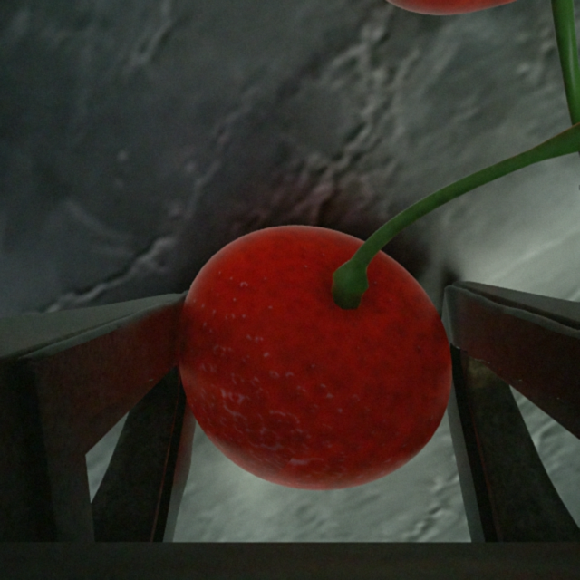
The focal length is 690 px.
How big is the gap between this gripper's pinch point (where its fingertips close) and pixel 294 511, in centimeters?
4.1

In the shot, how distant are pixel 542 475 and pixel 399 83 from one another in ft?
0.196

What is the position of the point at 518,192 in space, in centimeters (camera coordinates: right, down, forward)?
(3.6, -1.5, 10.9)

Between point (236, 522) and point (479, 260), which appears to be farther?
point (236, 522)

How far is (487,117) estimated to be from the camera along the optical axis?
105mm

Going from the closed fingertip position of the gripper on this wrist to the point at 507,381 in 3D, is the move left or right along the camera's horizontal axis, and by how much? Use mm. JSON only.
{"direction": "right", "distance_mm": 22}

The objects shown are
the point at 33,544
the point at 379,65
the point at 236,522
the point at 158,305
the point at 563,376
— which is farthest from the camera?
the point at 236,522

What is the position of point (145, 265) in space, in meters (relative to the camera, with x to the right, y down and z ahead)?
(-0.024, -0.004, 0.116)

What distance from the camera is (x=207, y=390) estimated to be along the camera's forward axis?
0.086 m

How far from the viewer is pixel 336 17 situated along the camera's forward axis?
101 mm

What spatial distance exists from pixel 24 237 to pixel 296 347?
5.8 cm

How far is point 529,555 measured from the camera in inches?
1.08

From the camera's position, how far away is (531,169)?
4.25 inches

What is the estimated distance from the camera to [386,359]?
3.31 inches

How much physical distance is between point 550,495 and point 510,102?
5.7 centimetres

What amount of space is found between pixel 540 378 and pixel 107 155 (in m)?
0.074

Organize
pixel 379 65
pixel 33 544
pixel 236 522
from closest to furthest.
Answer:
pixel 33 544
pixel 379 65
pixel 236 522

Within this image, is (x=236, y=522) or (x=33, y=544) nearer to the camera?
(x=33, y=544)

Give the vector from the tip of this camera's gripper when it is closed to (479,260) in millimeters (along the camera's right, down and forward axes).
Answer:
(27, -12, 1)

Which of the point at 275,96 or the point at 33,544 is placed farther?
the point at 275,96

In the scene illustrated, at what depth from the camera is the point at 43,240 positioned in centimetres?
11.4

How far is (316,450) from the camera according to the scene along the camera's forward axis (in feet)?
0.267

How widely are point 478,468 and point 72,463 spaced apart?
6.1 centimetres

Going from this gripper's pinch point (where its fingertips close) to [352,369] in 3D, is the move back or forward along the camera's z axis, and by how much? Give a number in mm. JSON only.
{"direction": "back", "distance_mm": 31}

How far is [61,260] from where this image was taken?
0.116 meters

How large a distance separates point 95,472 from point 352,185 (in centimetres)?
7.3

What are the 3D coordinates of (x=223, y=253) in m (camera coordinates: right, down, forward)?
(-0.009, -0.005, 0.094)
